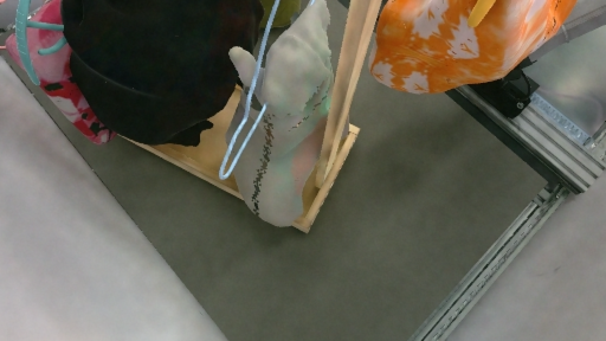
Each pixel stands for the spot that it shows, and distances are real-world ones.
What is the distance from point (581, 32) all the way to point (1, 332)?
0.899 metres

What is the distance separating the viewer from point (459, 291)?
0.733 meters

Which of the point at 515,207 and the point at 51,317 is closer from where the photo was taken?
the point at 51,317

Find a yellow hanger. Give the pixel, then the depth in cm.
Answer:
(484, 8), 36.4 cm

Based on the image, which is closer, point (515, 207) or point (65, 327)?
point (65, 327)

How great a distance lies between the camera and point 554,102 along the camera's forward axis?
875 mm

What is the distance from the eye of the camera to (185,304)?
0.606 metres

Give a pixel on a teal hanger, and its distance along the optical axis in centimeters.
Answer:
[24, 13], 36.4 centimeters

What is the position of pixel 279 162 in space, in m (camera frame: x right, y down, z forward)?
(-0.037, -0.012, 0.593)

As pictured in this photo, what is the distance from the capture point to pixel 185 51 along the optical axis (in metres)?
0.461

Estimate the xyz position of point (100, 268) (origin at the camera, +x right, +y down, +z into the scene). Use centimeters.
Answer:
(-22.2, 10.7, 40.5)

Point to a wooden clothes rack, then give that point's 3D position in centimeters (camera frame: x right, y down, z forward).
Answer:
(343, 95), at (4.7, -8.6, 42.3)

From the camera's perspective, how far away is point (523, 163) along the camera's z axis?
81.7 centimetres

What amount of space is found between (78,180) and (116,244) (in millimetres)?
165

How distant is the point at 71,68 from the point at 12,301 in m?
0.380

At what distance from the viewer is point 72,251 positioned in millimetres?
375

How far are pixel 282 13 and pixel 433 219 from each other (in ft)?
1.855

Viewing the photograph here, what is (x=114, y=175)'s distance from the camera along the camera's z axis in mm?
773

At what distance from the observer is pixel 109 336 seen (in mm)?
308

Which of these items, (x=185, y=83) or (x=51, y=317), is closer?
(x=51, y=317)
